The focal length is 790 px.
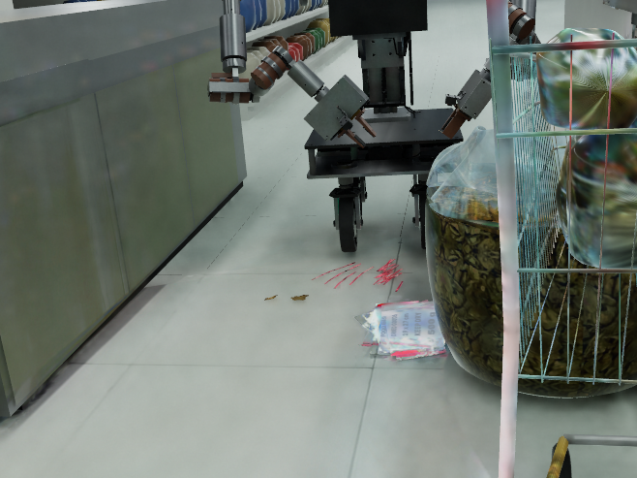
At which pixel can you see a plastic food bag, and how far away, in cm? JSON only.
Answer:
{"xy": [414, 325], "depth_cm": 198.7}

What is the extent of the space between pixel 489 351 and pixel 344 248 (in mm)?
925

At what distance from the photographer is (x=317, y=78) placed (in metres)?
1.924

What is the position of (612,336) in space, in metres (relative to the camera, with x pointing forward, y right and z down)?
(1.514, 0.569, 0.189)

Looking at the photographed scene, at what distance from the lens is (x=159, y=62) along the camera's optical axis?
8.230ft

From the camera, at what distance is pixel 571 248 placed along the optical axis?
105.2 cm

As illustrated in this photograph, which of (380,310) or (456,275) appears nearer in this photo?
(456,275)

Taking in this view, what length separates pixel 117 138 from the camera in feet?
7.153

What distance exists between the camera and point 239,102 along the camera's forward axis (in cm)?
220.7

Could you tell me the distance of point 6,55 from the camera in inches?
65.69

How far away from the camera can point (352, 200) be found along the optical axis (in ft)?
8.054

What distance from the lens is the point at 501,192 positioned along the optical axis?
0.737 meters

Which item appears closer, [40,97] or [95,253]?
[40,97]

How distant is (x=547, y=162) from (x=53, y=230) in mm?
1167

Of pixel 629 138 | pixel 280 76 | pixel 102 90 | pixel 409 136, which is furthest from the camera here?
pixel 409 136

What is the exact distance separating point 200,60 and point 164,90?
1.355ft

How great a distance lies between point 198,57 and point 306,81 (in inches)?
42.46

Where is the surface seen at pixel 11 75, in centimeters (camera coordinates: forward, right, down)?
(168.5, -65.2, -34.7)
